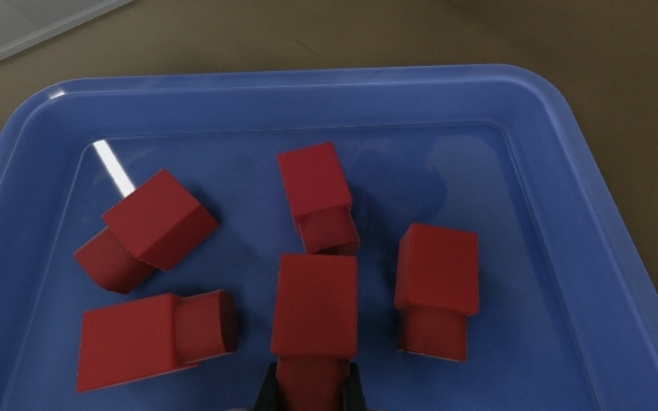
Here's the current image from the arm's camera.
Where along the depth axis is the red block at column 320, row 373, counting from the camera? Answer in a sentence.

The depth is 113mm.

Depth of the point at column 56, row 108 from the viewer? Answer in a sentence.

The point at column 56, row 108 sits about 191mm away.

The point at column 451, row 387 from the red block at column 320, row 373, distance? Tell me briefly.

Around 80mm, point to point.

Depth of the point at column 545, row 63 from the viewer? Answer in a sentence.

It's 247mm away.

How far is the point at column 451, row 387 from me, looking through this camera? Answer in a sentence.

That's 153mm.

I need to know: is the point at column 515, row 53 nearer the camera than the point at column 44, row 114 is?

no

